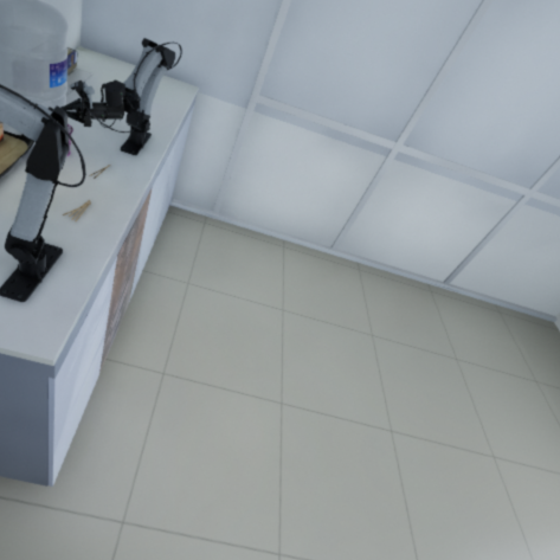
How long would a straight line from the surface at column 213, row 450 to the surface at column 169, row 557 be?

0.39 metres.

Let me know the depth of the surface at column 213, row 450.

1.79 metres.

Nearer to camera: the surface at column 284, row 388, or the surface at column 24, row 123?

The surface at column 24, row 123.

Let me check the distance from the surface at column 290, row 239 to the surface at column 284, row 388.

1.19 metres.

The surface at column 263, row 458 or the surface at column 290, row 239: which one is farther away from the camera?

The surface at column 290, row 239.

